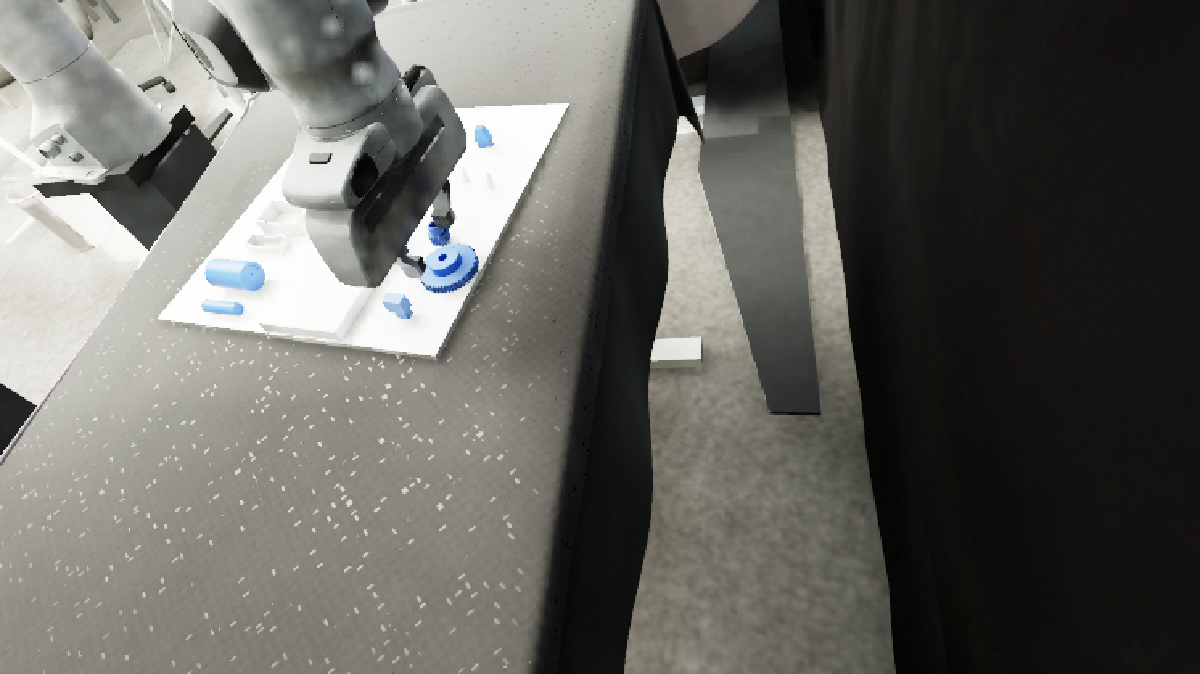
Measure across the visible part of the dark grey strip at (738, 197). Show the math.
Physical span ≈ 23.3 cm
Endpoints: (706, 201), (797, 192)
Apparent span = √((797 − 706)² + (201 − 192)²) = 91 px
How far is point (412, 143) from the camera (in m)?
0.529
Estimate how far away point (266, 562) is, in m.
0.529
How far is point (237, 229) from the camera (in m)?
0.827
